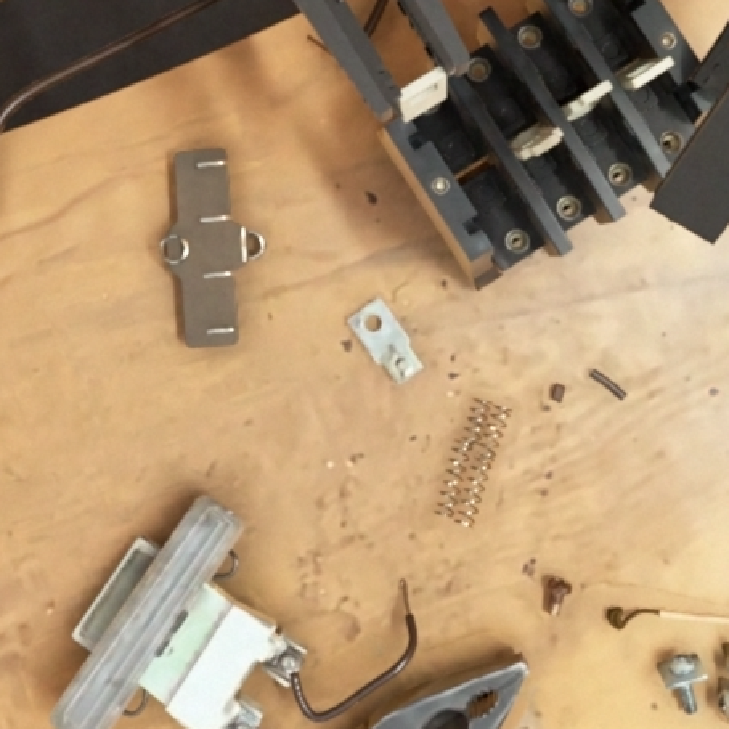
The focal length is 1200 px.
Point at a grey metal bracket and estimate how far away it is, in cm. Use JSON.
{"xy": [190, 252], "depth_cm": 37.0}
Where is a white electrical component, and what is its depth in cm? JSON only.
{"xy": [177, 633], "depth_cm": 34.8}
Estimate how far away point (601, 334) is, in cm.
37.6
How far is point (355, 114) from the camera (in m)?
0.381
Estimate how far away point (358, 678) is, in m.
0.370
